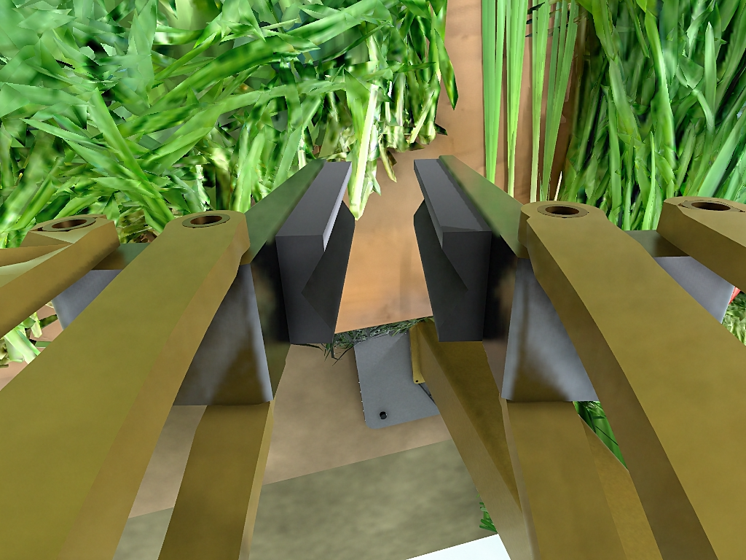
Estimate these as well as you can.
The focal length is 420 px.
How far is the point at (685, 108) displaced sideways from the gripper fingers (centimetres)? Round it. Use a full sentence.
The lateral shift required before the jaws line up with the point at (685, 108) is 21 cm to the right.

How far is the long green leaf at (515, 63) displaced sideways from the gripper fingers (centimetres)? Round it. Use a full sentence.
The lateral shift required before the jaws line up with the long green leaf at (515, 63) is 10 cm to the right.

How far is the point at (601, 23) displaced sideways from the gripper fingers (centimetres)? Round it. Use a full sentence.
The lateral shift required before the jaws line up with the point at (601, 23) is 15 cm to the right.

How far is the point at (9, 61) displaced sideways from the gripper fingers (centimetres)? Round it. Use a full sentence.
The lateral shift required before the jaws line up with the point at (9, 61) is 12 cm to the left.

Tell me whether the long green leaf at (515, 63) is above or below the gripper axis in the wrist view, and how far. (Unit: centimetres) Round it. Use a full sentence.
Aligning the fingers with the long green leaf at (515, 63), as seen in the wrist camera, takes a vertical move of 4 cm up.

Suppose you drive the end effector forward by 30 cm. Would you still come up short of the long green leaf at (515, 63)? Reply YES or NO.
NO

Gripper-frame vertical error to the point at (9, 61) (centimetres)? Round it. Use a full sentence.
The up/down move of the end effector in its own frame that lines it up with the point at (9, 61) is 4 cm up.

